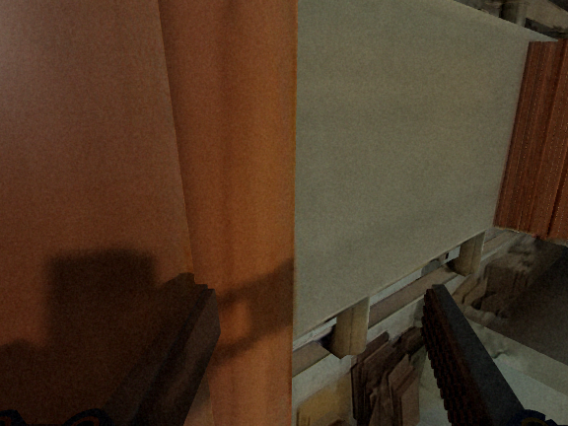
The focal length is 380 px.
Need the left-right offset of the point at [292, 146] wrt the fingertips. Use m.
Left by 0.015 m.
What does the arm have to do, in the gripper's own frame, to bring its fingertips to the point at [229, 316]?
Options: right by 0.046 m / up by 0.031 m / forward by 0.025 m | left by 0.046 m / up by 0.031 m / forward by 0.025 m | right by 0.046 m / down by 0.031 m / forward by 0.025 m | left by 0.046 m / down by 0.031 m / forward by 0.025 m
left by 0.046 m / down by 0.031 m / forward by 0.025 m
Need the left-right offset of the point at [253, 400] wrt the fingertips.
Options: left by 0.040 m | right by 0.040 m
left by 0.040 m
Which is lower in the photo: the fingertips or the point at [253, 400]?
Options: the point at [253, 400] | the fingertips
the point at [253, 400]
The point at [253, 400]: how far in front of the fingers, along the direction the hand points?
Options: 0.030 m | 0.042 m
0.030 m
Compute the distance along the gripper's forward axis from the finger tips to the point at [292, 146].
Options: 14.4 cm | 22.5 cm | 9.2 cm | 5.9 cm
5.9 cm
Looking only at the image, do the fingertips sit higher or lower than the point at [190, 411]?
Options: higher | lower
higher
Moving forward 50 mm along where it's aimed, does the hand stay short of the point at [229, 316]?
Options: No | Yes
No
